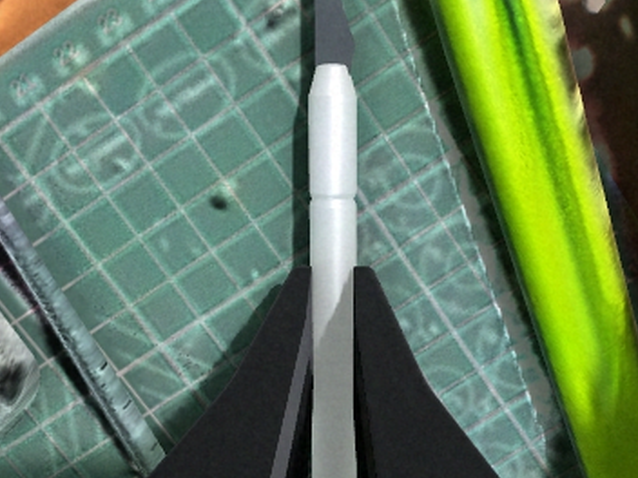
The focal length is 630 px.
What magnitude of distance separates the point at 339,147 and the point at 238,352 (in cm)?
4.8

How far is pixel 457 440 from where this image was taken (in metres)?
0.065

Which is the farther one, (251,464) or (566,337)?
(566,337)

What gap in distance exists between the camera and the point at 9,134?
0.117 meters

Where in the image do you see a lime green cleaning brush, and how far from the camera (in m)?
[530, 104], 0.097 m

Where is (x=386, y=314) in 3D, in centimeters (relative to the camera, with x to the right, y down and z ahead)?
(1.0, 1.1, 9.0)

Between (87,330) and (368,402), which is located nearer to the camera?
(368,402)

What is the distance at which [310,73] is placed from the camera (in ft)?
0.374

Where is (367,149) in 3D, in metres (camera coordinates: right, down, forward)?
(0.009, -0.017, 0.116)

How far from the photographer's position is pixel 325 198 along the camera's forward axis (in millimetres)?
103

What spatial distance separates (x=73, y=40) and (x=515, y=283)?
9.3cm

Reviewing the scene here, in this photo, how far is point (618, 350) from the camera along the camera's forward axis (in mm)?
106

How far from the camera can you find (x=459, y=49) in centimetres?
9.9

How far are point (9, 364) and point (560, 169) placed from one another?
0.335ft

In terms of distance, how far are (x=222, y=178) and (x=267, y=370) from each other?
5.0cm

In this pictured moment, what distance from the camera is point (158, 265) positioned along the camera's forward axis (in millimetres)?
122

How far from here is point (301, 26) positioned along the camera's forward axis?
4.43 inches
